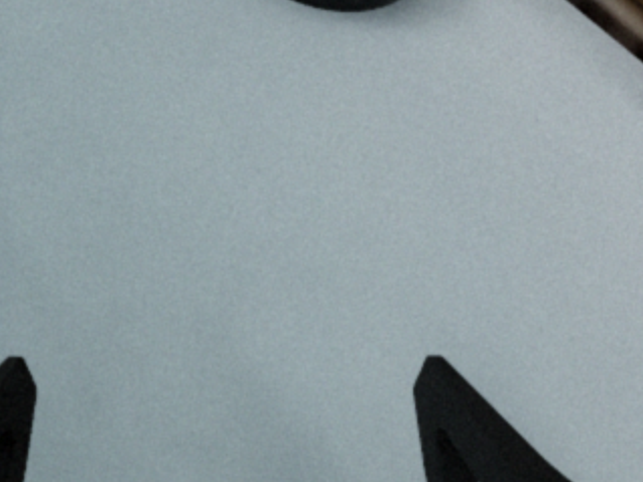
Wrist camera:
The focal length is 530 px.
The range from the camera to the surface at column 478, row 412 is 103 millimetres.
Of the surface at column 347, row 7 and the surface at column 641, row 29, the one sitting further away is the surface at column 641, row 29.
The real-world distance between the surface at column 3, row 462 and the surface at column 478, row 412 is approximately 94 millimetres.
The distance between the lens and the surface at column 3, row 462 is 95 millimetres.
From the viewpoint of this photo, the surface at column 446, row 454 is 115 millimetres away.
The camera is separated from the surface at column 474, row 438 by 100 millimetres.
